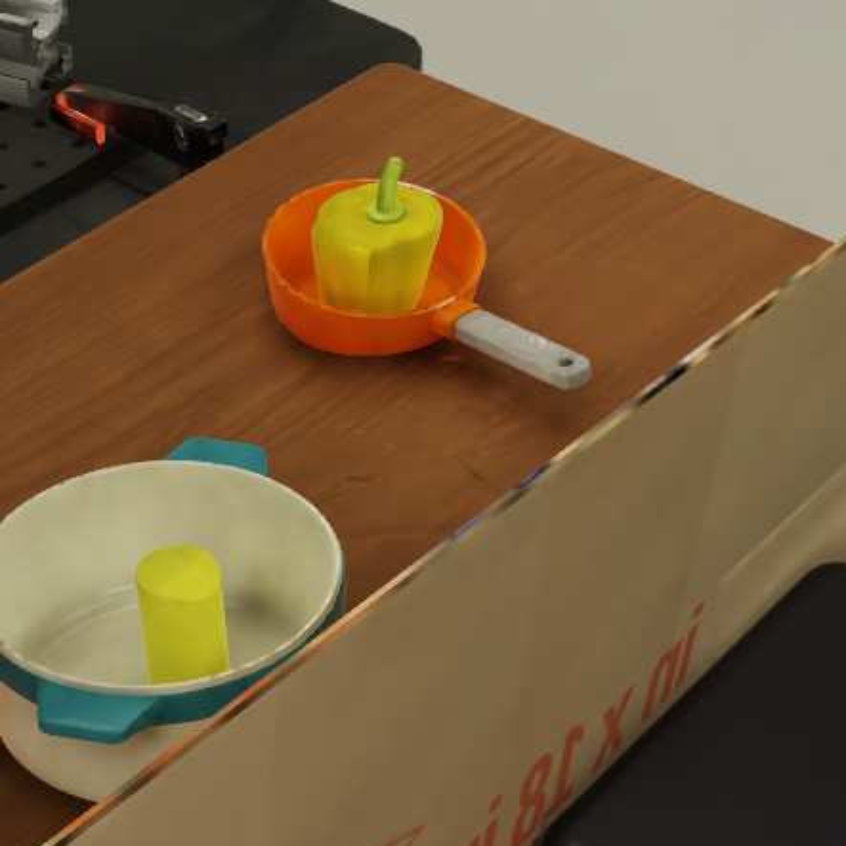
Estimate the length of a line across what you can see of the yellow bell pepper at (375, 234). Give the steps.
Actual size ≈ 4.6 cm
Endpoints: (317, 217), (433, 252)
Size in the image = √((433 - 317)² + (252 - 217)²) = 121 px
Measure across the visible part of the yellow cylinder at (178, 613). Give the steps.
Actual size ≈ 2.7 cm
Endpoints: (139, 618), (223, 609)
Size in the image = √((223 - 139)² + (618 - 609)²) = 84 px
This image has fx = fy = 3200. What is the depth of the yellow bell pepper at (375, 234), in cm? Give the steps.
Depth = focal length · actual size / size in the image = 3200 · 4.6 / 121 = 121.7 cm
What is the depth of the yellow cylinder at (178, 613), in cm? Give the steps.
Depth = focal length · actual size / size in the image = 3200 · 2.7 / 84 = 102.9 cm
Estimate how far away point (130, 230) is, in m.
1.32
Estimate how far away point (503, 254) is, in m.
1.31
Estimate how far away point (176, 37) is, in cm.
154.3
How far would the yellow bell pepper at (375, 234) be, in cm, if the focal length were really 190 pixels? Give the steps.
Depth = focal length · actual size / size in the image = 190 · 4.6 / 121 = 7.2 cm
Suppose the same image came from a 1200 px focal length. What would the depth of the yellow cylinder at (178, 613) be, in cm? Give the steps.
Depth = focal length · actual size / size in the image = 1200 · 2.7 / 84 = 38.6 cm
